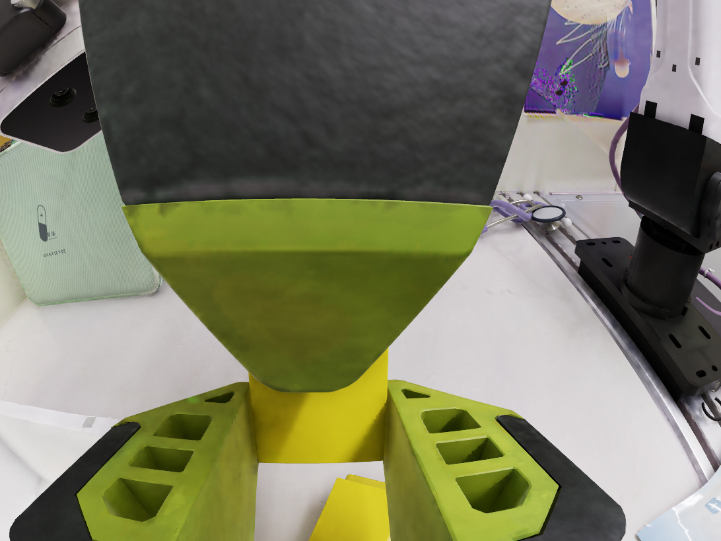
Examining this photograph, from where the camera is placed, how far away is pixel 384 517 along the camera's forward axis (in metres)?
0.13

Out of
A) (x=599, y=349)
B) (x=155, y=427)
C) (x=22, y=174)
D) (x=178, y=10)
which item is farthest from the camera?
(x=22, y=174)

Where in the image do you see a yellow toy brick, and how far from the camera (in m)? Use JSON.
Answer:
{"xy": [363, 513], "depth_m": 0.134}

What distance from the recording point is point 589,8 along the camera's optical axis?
373 mm

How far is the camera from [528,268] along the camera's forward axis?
1.126 ft

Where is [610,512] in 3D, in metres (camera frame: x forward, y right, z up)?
(0.034, 0.035, -0.032)

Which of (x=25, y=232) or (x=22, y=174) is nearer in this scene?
(x=22, y=174)

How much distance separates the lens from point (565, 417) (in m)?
0.20

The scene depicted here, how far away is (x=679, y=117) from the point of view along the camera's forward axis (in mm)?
157

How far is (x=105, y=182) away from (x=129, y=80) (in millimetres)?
359

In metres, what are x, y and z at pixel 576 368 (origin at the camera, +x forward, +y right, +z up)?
(0.227, 0.158, -0.069)

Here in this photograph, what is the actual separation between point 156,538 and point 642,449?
0.825 ft

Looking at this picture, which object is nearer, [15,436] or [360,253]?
[360,253]

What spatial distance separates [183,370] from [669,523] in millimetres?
350

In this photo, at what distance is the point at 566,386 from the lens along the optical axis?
0.708ft

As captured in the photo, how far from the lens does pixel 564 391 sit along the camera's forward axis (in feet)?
0.70

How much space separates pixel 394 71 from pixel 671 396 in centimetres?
30.0

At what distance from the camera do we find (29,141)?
74 mm
